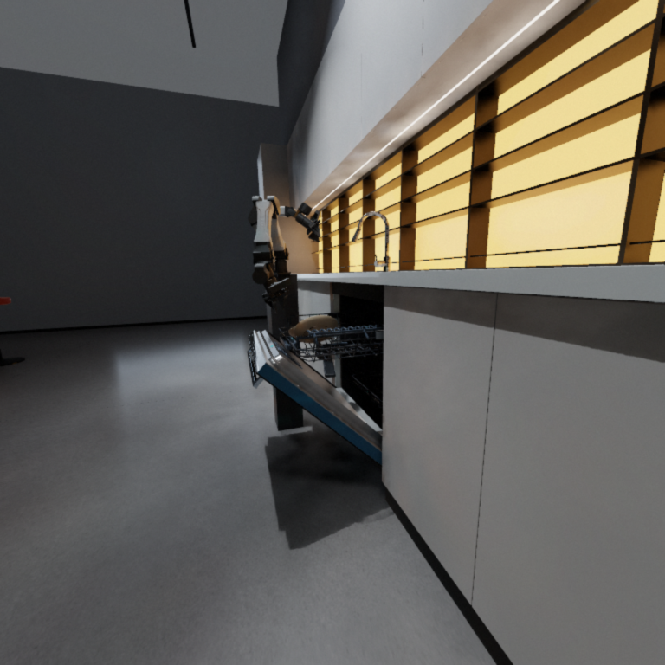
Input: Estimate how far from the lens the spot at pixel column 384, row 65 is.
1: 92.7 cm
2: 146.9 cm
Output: 2
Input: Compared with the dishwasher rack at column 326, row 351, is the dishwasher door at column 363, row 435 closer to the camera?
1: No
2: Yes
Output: 2
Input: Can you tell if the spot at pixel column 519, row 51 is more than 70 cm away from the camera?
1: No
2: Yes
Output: 2
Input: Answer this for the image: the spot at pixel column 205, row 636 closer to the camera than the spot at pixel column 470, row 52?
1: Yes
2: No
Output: 1
